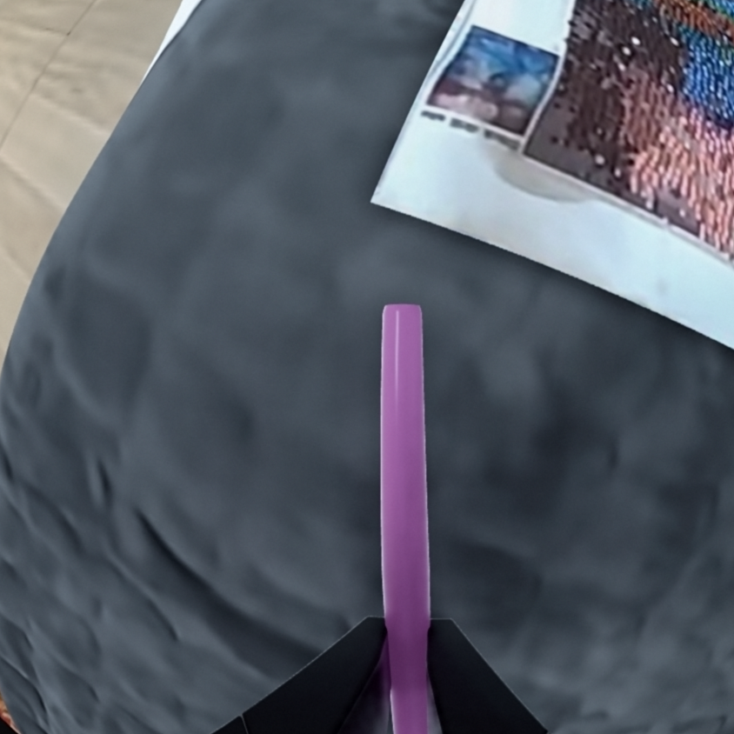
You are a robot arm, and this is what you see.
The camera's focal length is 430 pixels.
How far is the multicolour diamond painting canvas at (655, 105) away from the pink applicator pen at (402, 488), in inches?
5.1

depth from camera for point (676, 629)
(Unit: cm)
10.5

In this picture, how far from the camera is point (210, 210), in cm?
12.4

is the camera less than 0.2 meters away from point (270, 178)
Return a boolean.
true

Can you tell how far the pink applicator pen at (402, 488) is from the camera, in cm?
5.7

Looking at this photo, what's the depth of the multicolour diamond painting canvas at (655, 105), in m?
0.091

